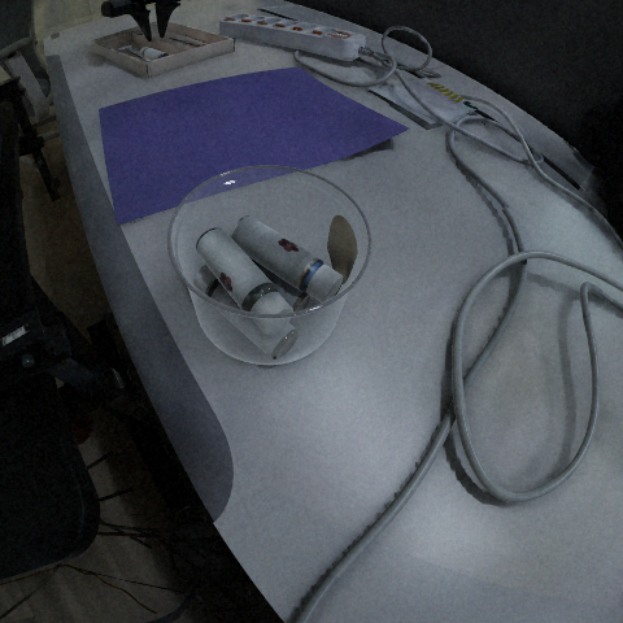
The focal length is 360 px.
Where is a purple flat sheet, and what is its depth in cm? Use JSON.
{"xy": [286, 112], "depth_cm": 42.0}
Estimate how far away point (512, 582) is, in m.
0.128
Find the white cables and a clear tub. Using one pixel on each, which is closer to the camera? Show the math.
White cables: pixel (462, 384), depth ≈ 20.2 cm
Clear tub: pixel (325, 207), depth ≈ 23.2 cm
Comparison: 20.2 < 23.2
Answer: white cables
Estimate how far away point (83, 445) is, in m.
0.793
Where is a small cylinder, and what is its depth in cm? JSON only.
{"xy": [280, 257], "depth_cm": 21.9}
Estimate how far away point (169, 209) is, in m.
0.308
